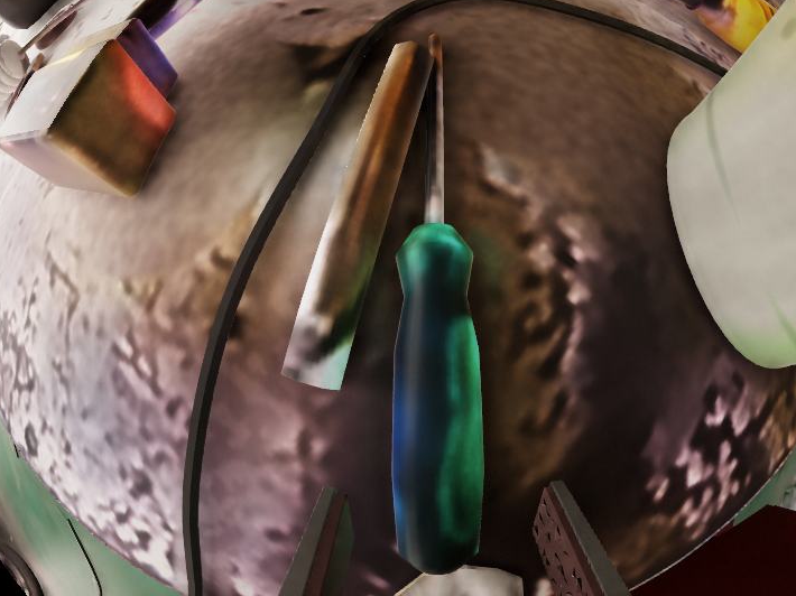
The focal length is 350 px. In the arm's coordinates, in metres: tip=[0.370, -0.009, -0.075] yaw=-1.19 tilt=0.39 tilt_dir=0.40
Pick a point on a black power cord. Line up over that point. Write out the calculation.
Black power cord: pixel (224, 318)
Where the gripper would land: (443, 512)
Error right in the picture: about -0.079 m
Error up in the picture: about 0.058 m
Picture right, in the arm's axes = (cos(yaw), sin(yaw)) = (cos(-1.19), sin(-1.19)) = (0.372, -0.928)
Picture up, in the arm's axes = (-sin(yaw), cos(yaw)) = (0.928, 0.372)
Move = error right * picture right + error up * picture up = -0.079 * (0.372, -0.928) + 0.058 * (0.928, 0.372) = (0.024, 0.095) m
Goal = tip + move = (0.370, -0.009) + (0.024, 0.095) = (0.394, 0.086) m
Distance to move = sqrt(0.024^2 + 0.095^2) = 0.098 m
Already lined up (within 0.02 m)? 0.098 >= 0.02, so no
